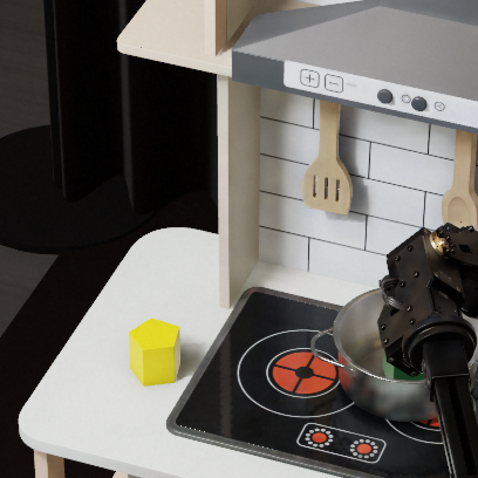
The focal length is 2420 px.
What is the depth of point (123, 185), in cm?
303.5
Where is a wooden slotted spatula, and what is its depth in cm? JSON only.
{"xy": [328, 159], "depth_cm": 194.6}
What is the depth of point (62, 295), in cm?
286.6
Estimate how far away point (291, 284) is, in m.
2.037
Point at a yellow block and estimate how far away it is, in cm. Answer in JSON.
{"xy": [164, 359], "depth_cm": 191.1}
